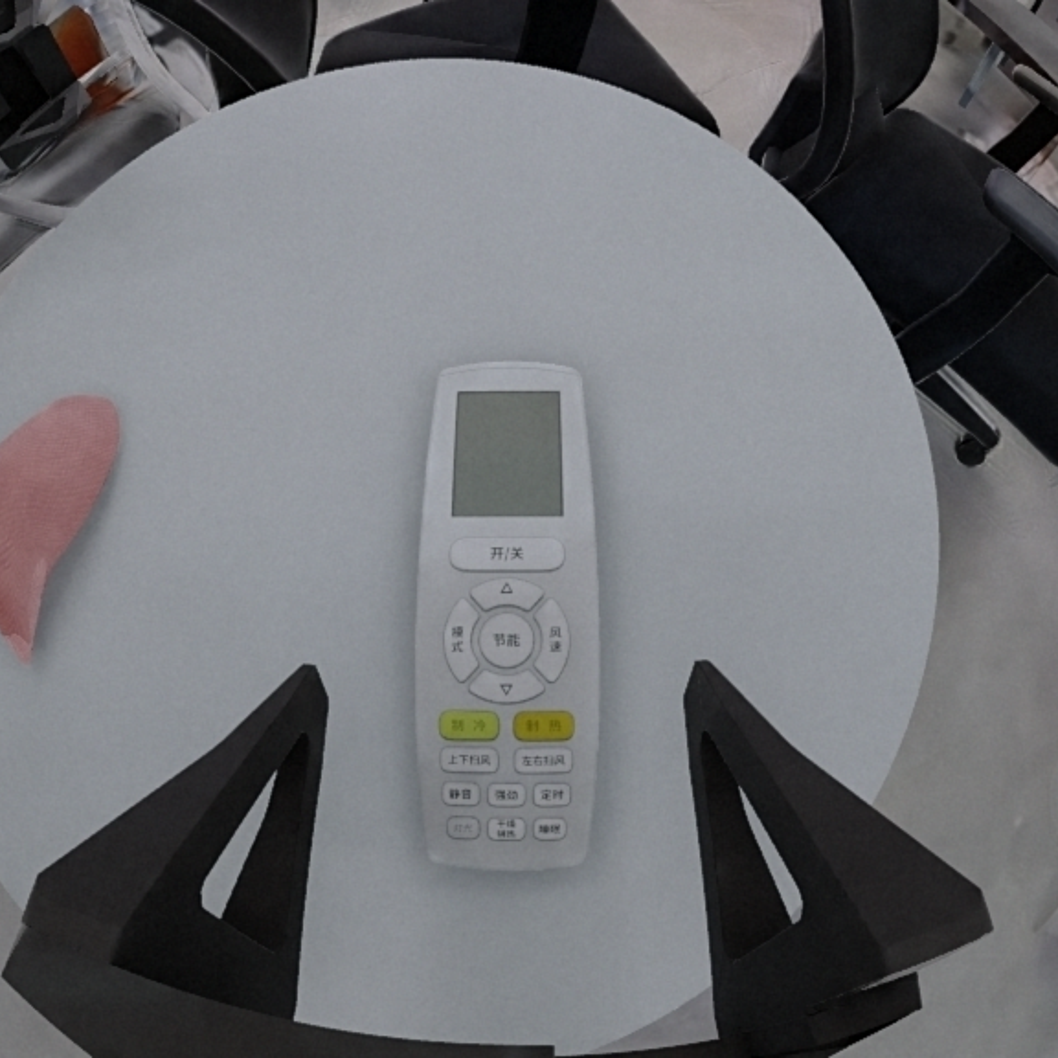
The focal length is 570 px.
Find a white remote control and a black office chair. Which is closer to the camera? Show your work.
White remote control: at (524, 638), depth: about 15.2 cm
Black office chair: at (878, 179), depth: about 49.7 cm
Depths: 15.2 < 49.7
Closer to the camera: white remote control
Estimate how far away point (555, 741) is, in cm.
14.5
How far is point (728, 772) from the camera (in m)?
0.103
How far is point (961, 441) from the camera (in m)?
0.882
